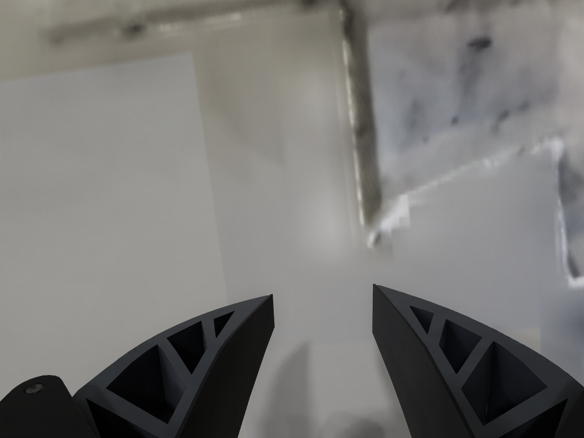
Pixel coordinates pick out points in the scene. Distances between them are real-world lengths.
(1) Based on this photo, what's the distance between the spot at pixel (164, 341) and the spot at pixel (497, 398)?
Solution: 68mm
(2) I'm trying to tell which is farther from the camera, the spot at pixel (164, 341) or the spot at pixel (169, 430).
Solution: the spot at pixel (164, 341)
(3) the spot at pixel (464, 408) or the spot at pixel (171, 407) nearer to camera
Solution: the spot at pixel (464, 408)
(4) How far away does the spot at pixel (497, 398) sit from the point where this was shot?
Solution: 85mm
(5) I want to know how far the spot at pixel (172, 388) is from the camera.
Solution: 84mm
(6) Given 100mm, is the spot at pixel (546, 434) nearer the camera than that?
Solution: yes
